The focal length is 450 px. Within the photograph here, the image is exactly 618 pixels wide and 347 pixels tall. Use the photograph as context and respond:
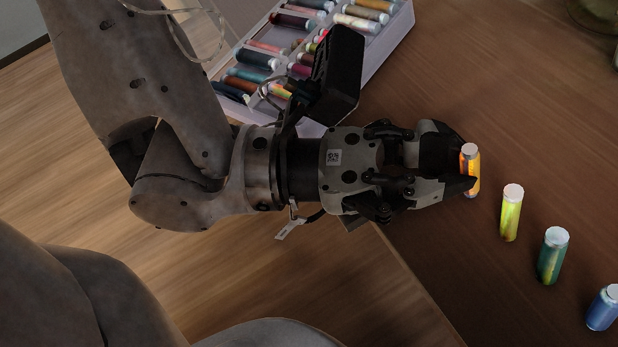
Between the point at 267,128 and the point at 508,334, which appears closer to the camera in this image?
the point at 508,334

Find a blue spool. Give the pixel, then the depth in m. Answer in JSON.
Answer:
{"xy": [598, 316], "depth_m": 0.292}

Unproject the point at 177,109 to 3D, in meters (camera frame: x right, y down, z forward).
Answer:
(-0.106, -0.052, 0.363)

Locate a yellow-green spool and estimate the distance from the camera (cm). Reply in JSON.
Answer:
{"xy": [516, 190], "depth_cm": 32.6}

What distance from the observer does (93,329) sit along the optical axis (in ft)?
0.610

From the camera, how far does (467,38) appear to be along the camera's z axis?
0.516 metres

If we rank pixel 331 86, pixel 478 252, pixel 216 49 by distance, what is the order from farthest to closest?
pixel 478 252 → pixel 216 49 → pixel 331 86

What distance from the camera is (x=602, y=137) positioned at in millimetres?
399

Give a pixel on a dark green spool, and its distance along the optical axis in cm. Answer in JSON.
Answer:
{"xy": [551, 239], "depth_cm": 29.9}

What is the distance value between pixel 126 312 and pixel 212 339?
629mm

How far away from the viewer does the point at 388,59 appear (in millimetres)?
533

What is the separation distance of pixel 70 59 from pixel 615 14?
0.426 m

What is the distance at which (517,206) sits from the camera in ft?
1.087

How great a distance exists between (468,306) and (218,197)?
0.715 ft

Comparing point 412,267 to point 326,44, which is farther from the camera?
point 412,267

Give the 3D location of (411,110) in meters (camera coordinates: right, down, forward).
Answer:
(0.109, -0.067, 0.478)

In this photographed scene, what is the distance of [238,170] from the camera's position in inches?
14.50

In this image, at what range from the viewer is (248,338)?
0.764 m

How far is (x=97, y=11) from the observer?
34.3 cm

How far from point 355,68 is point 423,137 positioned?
97 mm
